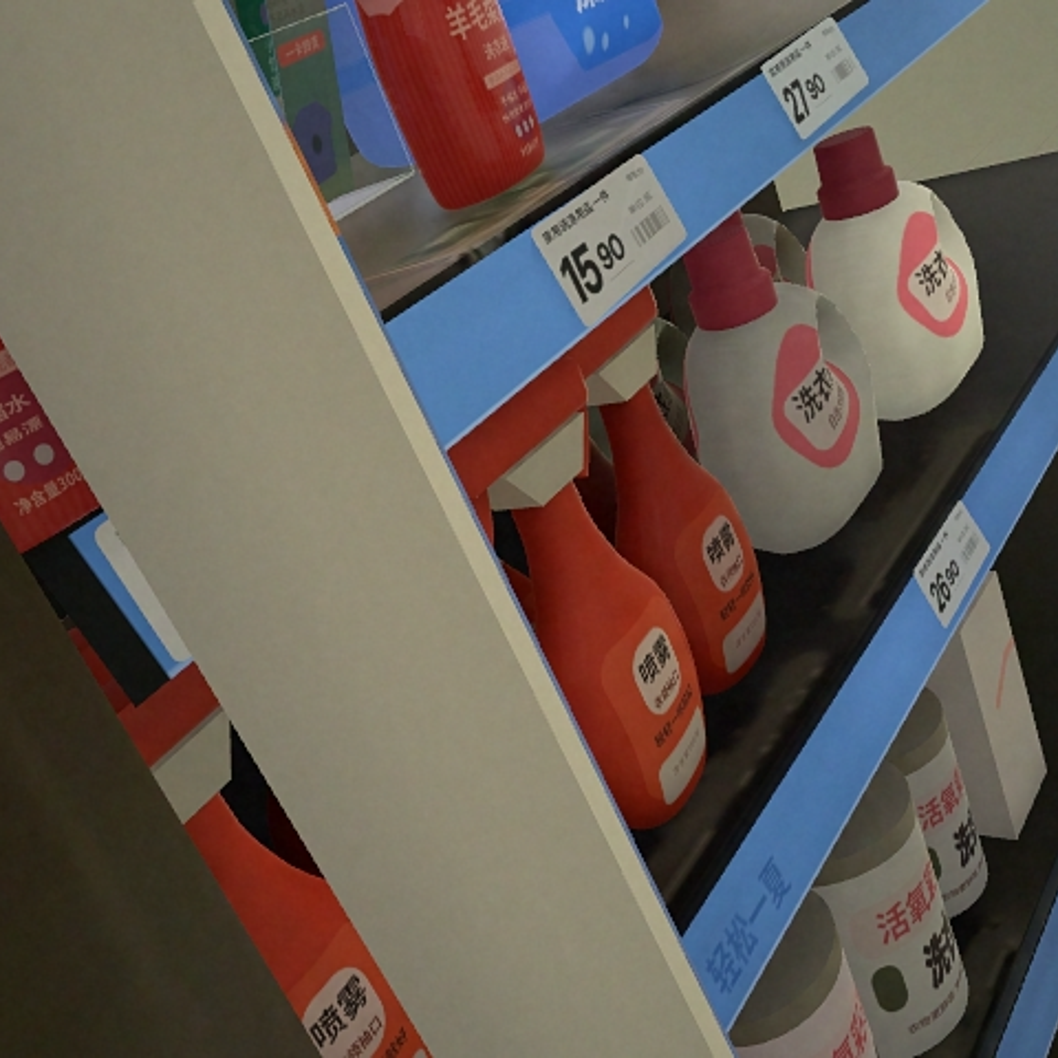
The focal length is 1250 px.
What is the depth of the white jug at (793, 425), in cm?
69.5
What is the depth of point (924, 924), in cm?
70.7
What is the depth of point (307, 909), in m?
0.416
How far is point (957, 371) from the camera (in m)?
0.785
